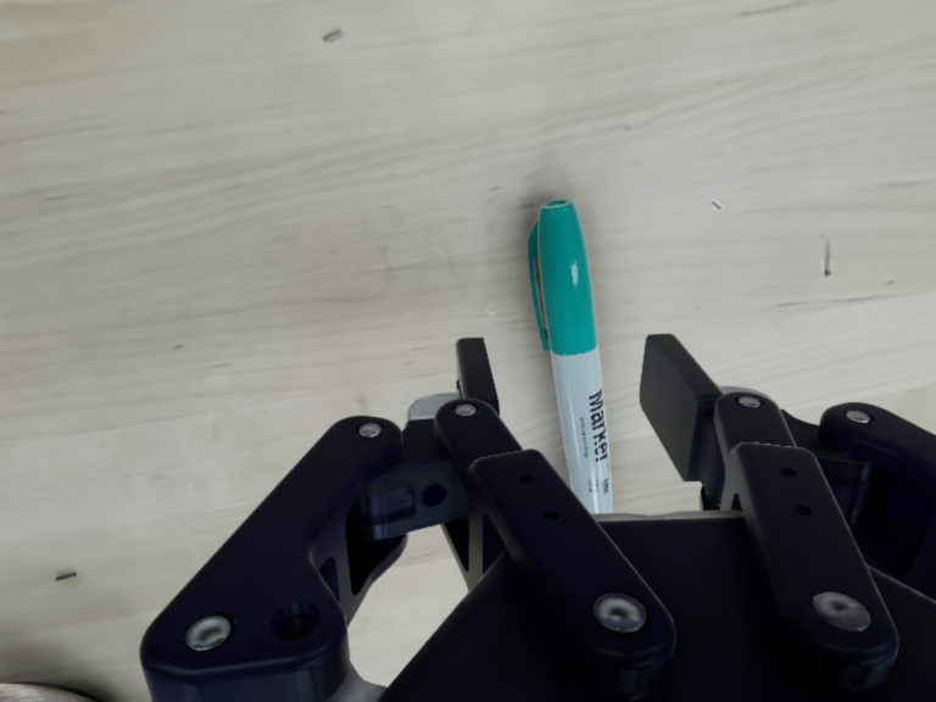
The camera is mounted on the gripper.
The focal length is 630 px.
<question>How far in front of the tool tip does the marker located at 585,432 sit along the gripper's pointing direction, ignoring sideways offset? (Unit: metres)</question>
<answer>approximately 0.039 m</answer>
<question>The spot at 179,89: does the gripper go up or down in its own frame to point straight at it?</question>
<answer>up</answer>
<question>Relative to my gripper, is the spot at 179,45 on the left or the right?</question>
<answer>left</answer>
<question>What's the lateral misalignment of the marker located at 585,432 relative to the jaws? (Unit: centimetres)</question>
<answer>1.8 cm right</answer>
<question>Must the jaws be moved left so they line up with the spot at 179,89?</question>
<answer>yes</answer>
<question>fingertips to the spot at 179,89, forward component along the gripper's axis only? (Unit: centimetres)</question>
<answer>approximately 6.0 cm</answer>
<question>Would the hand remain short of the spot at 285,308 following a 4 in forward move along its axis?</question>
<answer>no</answer>
